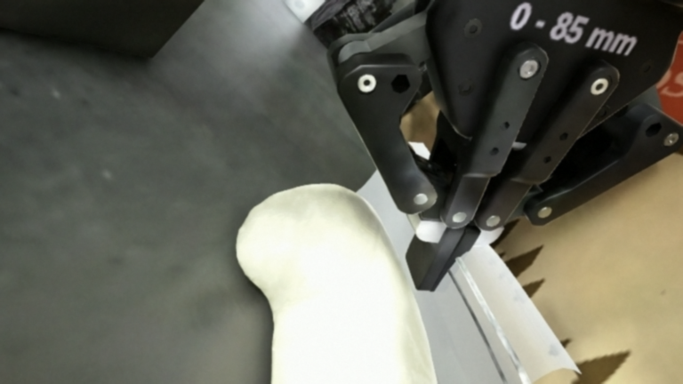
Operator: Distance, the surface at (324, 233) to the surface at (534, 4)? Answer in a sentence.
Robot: They're about 10.5 centimeters apart.
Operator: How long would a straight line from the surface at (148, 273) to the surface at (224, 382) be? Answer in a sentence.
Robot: They're about 4.1 centimeters apart.
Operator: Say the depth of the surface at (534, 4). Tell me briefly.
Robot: Approximately 11.8 centimeters.
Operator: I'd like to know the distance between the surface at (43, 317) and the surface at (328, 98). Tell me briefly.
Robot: Close to 39.0 centimeters.
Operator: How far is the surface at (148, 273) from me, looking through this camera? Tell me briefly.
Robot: Around 13.8 centimeters.
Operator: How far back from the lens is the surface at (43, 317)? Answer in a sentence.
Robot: It's about 10.5 centimeters away.
